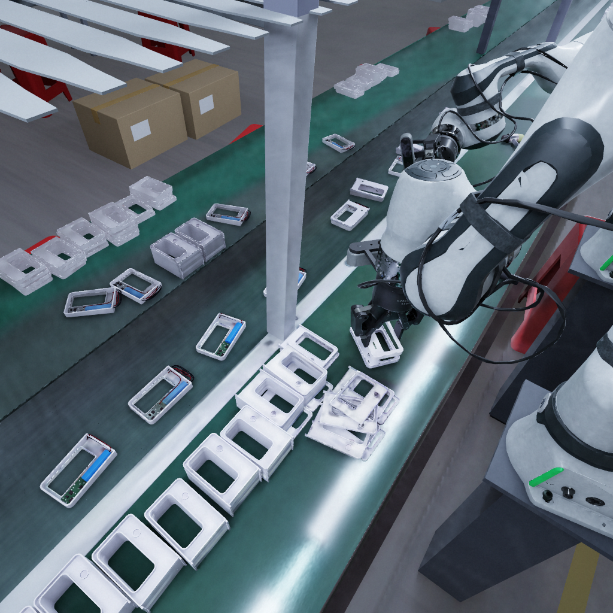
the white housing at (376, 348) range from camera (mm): 781
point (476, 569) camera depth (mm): 987
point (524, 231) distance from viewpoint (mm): 398
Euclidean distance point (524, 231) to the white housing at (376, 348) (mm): 417
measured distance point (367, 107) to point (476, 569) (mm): 1525
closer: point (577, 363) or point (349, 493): point (349, 493)
